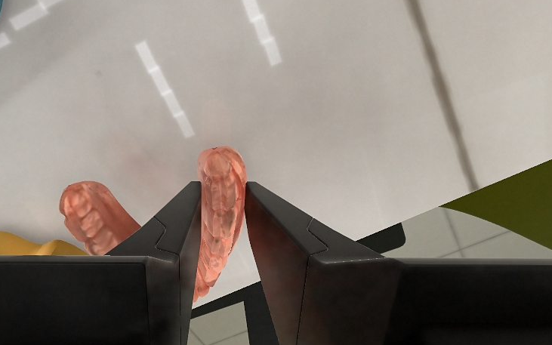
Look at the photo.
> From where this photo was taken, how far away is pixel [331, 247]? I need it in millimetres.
69
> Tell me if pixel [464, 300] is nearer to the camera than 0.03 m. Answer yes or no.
No.
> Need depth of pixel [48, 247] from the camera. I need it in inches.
5.2
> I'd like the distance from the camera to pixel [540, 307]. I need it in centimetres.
5.1
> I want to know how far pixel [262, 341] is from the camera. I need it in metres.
0.380
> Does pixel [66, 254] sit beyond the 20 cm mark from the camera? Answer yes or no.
No.
